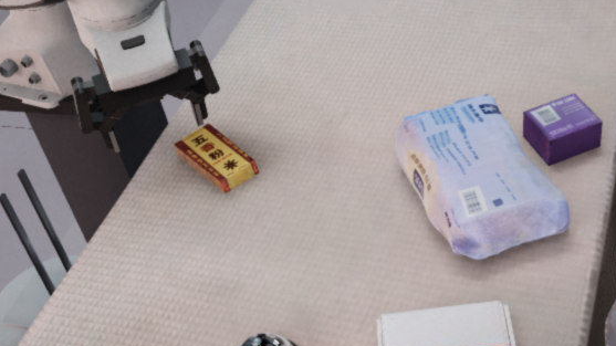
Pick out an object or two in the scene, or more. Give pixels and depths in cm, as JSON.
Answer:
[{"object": "tissue pack", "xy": [463, 140], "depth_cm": 114.1}, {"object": "dark purple box", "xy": [551, 122], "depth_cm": 117.1}]

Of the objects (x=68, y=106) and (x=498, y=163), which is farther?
(x=68, y=106)

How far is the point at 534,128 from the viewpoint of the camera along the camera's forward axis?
1.177 m

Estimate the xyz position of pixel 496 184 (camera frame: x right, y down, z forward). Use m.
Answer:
(0.202, 0.012, 1.079)

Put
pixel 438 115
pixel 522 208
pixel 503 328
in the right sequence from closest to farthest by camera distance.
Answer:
pixel 503 328
pixel 522 208
pixel 438 115

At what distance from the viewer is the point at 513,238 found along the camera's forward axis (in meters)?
1.064

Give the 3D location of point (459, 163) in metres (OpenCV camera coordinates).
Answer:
(0.168, -0.011, 1.114)

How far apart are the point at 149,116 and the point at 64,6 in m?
0.253

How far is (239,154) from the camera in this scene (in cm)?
126.6

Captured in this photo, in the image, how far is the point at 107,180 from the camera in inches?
60.81

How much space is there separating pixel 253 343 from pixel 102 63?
313 mm

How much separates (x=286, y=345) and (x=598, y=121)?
451mm

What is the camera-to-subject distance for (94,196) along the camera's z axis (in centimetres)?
158.3

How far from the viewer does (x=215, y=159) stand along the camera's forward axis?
126.7 cm

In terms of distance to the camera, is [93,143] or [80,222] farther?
[80,222]

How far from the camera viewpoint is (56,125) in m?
1.493

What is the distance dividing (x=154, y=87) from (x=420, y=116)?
0.390 m

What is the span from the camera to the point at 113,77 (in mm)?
881
